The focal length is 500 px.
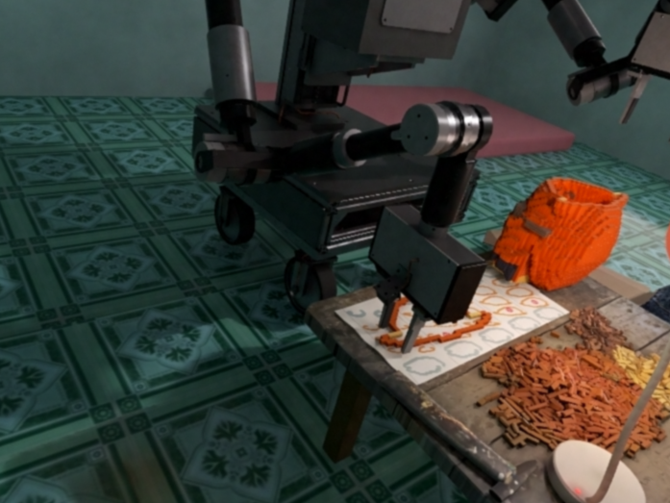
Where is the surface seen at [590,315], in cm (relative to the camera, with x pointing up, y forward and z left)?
(-11.3, 88.1, -44.4)

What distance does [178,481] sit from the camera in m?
0.793

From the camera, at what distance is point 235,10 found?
76.9 centimetres

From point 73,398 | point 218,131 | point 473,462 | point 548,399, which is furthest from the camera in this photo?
point 218,131

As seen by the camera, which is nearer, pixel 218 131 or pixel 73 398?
pixel 73 398

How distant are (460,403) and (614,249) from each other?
159.6 cm

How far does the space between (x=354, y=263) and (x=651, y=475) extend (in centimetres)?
96.1

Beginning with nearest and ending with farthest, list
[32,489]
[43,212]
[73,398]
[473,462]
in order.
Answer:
[473,462] < [32,489] < [73,398] < [43,212]

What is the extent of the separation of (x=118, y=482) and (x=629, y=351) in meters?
0.841

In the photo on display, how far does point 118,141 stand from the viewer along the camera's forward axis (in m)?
1.910

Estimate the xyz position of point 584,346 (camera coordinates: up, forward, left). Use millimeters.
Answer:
(-151, 798, -393)

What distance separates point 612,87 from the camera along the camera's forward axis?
1.046 m

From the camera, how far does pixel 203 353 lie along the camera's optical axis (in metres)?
1.043

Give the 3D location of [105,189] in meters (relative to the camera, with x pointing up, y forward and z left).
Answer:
(0.197, 1.570, 0.740)

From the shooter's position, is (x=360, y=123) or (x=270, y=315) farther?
(x=360, y=123)

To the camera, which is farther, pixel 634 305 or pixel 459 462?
pixel 634 305

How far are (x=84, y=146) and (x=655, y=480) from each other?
190.4 centimetres

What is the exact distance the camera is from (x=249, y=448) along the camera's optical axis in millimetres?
872

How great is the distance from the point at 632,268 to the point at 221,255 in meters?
1.448

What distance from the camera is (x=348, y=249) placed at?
1.043 m

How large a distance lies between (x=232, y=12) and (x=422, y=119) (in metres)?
0.432

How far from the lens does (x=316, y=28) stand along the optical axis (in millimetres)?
1008

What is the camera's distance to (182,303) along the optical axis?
1.166m
